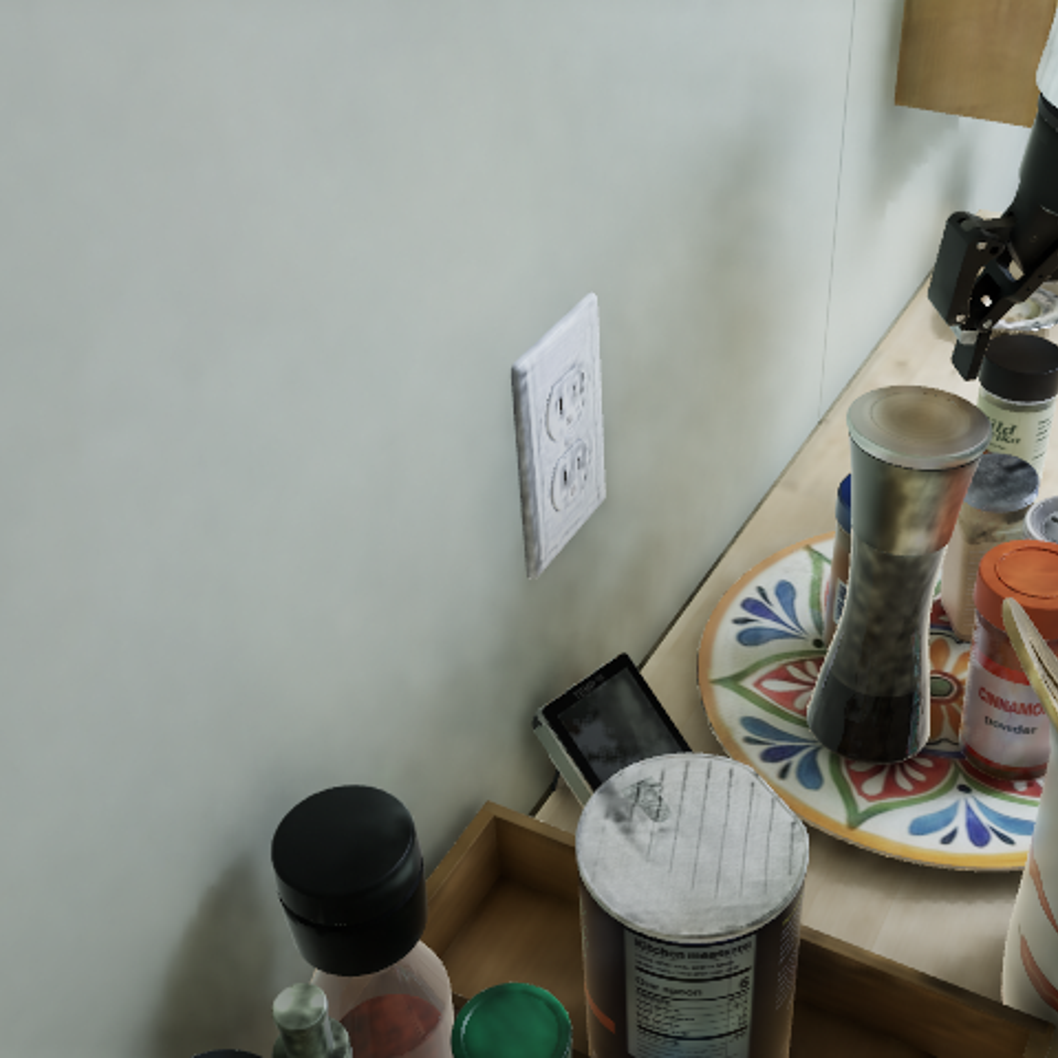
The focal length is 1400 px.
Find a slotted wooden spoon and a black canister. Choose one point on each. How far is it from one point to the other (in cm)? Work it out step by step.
Slotted wooden spoon: pixel (1043, 662), depth ~ 46.1 cm
Black canister: pixel (728, 966), depth ~ 49.1 cm
Offset across the image ~ 14.9 cm
Depth offset = 49.1 - 46.1 = 3.0 cm
Total distance = sqrt(offset across the image**2 + depth offset**2) = sqrt(14.9**2 + 3.0**2) = 15.2 cm
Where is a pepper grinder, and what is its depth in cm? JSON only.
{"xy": [882, 631], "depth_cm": 68.6}
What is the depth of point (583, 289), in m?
0.613
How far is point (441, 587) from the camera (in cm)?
57.4
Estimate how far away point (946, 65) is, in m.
0.917
